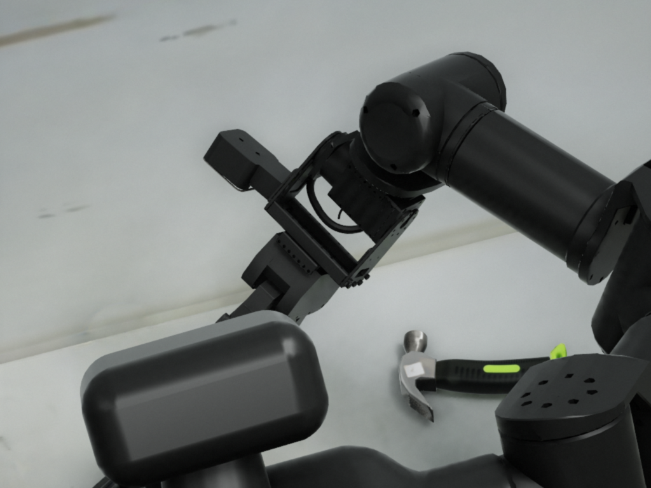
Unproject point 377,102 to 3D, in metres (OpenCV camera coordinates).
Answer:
(0.042, -0.113, 1.949)

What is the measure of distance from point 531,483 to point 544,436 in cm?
3.6

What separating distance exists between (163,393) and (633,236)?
492 millimetres

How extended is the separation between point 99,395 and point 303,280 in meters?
0.576

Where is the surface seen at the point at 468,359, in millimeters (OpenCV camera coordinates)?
(132, 107, 2241)

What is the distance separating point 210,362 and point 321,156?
0.564 meters

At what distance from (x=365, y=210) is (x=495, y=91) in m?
0.145

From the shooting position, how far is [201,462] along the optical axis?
4.901 feet

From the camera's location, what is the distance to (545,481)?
5.110 ft

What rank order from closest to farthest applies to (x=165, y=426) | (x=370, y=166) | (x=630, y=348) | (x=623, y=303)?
(x=165, y=426)
(x=630, y=348)
(x=623, y=303)
(x=370, y=166)

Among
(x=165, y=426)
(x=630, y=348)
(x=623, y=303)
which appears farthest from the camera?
(x=623, y=303)

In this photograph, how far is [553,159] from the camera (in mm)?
1916

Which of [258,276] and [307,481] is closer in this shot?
[307,481]

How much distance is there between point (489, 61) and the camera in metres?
2.022

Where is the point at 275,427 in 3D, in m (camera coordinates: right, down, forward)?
(-0.031, 0.112, 1.492)

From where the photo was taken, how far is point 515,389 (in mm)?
1614

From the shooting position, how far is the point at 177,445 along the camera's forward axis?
1.484 m

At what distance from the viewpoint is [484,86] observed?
199.5 centimetres

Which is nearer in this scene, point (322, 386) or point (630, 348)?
point (322, 386)

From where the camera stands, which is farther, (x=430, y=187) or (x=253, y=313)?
(x=430, y=187)

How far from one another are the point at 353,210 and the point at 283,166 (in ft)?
0.303

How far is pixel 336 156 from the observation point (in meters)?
2.024

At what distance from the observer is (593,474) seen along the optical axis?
1.552 m
